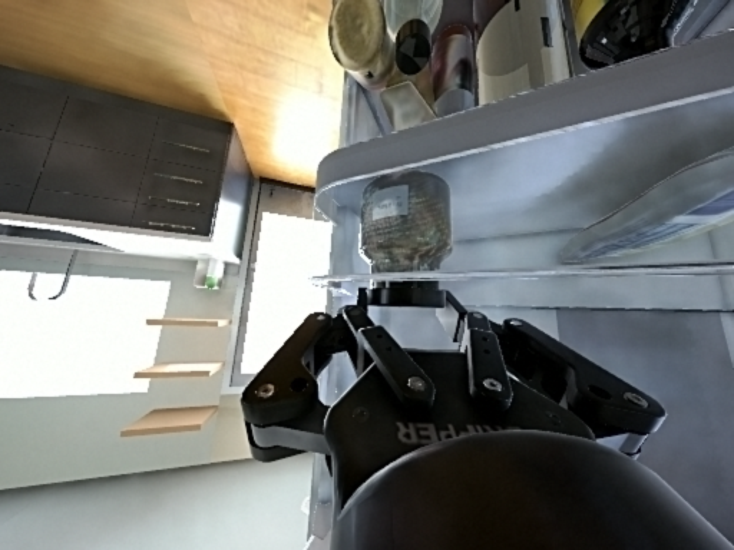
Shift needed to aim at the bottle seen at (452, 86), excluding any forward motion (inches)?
3.1 to the right, then 8.1 up
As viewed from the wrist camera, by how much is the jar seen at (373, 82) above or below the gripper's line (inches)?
8.1 up
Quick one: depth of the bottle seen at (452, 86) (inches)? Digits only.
10.3
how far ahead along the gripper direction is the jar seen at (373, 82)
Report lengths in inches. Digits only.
6.2
